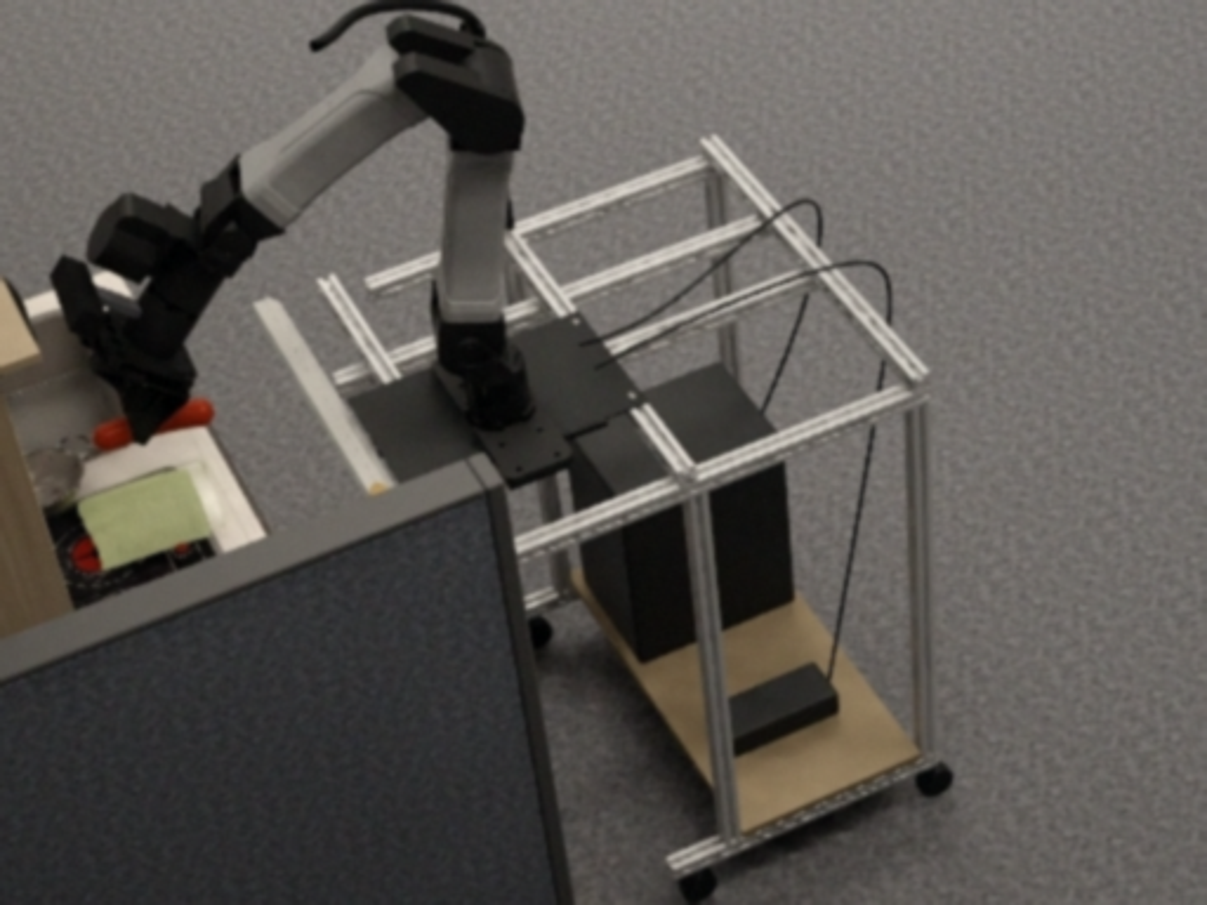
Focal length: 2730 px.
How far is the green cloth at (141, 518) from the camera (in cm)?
254.3
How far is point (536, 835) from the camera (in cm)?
252.8
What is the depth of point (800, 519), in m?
3.44
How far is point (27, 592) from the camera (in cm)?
228.9
